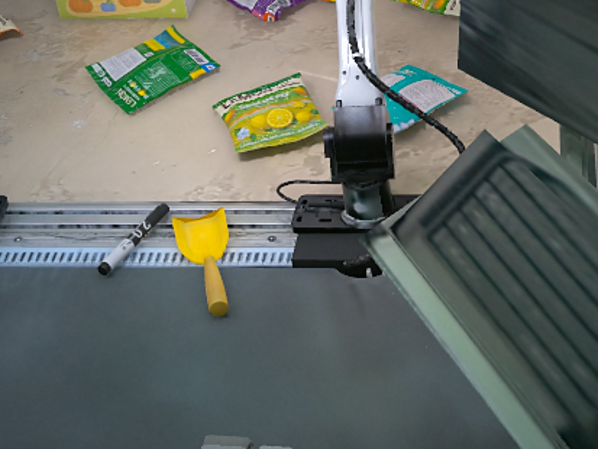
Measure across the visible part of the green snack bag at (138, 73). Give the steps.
Real size ≈ 15.7 cm
Edge pixels: (104, 91), (196, 45)
Size in the image = √((196 − 104)² + (91 − 45)²) = 103 px
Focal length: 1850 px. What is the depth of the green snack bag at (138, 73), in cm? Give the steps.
Depth = focal length × real size / size in the image = 1850 × 15.7 / 103 = 282.0 cm
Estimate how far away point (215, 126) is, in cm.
264.3
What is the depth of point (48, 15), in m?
2.940
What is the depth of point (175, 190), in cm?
253.3
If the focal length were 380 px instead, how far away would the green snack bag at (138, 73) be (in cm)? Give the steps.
Depth = focal length × real size / size in the image = 380 × 15.7 / 103 = 57.9 cm
